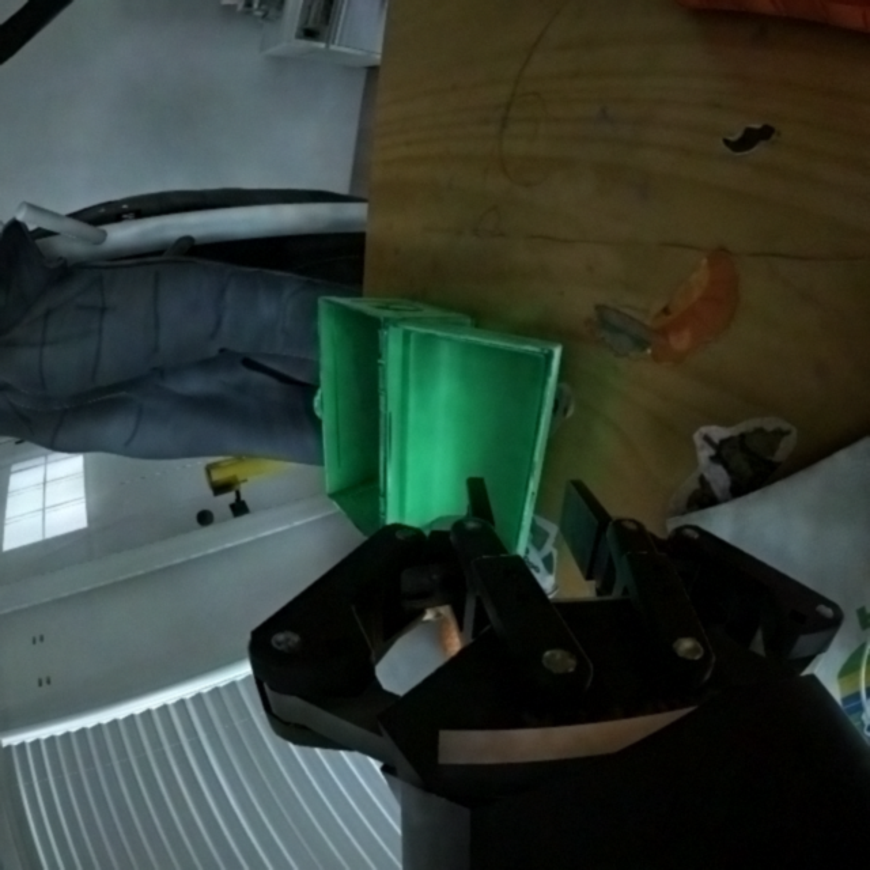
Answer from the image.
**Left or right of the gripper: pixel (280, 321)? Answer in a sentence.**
Compared with the jaws, pixel (280, 321) is off to the left.

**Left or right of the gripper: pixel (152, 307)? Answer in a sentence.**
Compared with the jaws, pixel (152, 307) is off to the left.

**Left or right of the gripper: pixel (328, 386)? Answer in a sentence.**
Compared with the jaws, pixel (328, 386) is off to the left.

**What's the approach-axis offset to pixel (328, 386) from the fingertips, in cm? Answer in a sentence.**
Projected onto the approach axis, the distance from the fingertips to pixel (328, 386) comes to 12.0 centimeters.

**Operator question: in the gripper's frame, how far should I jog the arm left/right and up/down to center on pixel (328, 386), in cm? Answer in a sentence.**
The sideways and vertical offset from the gripper's axis to pixel (328, 386) is 10.2 centimeters left and 2.2 centimeters up.

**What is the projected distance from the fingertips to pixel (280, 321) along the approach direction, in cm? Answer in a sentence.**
The axial distance from the jaws to pixel (280, 321) is 27.9 centimeters.

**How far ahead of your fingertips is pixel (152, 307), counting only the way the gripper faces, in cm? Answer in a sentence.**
Along the gripper's pointing direction, pixel (152, 307) lies ahead of the fingertips by 20.0 centimeters.

